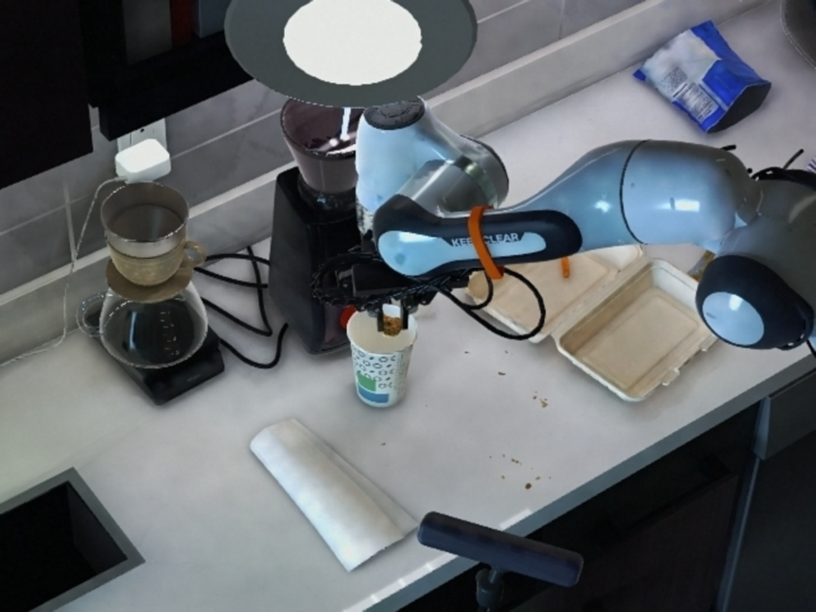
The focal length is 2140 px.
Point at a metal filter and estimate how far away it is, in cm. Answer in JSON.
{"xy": [144, 219], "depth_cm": 268.6}
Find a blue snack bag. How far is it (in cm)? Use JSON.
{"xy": [686, 66], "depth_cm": 317.6}
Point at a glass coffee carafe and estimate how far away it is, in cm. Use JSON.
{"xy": [171, 328], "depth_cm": 270.5}
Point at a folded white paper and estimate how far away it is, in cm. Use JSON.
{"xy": [291, 457], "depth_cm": 265.4}
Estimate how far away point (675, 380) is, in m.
2.793
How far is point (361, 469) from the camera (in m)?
2.672
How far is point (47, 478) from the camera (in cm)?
264.7
